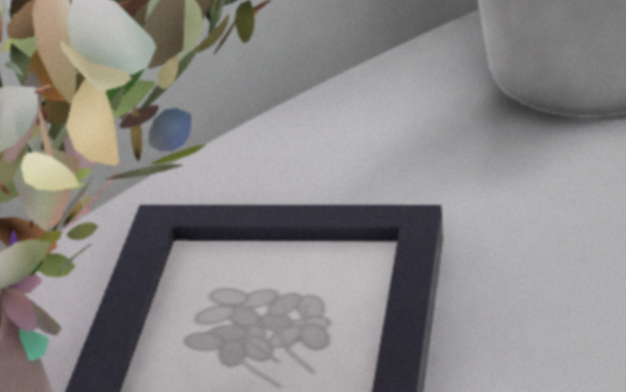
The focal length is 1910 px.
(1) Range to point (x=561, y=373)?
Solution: 639 mm
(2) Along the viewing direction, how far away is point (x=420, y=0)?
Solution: 882 mm
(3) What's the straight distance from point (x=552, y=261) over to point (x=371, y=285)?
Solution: 70 mm
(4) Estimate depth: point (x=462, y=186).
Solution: 751 mm
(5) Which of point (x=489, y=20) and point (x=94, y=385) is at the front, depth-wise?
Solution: Point (x=94, y=385)
